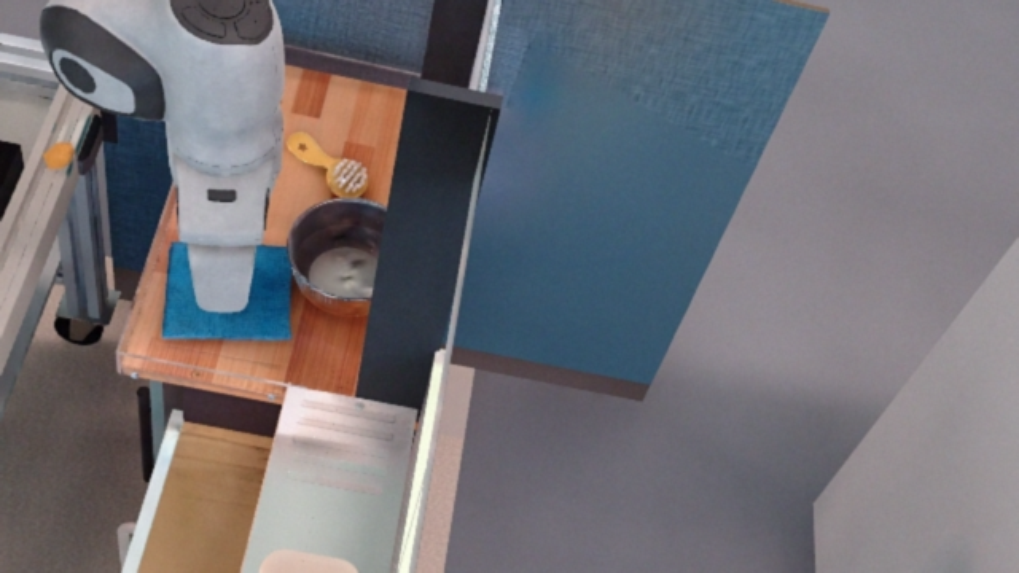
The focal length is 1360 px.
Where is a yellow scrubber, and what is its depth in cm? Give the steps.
Position in the image: (341, 171)
Edges: (286, 146), (365, 188)
Apparent span = sqrt((365 - 286)^2 + (188 - 146)^2) = 89 px
Real span ≈ 9.1 cm
Depth = focal length * real span / apparent span = 1360 * 9.1 / 89 = 139.1 cm
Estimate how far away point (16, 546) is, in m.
1.567
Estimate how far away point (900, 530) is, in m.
1.451
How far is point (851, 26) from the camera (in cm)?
240.7
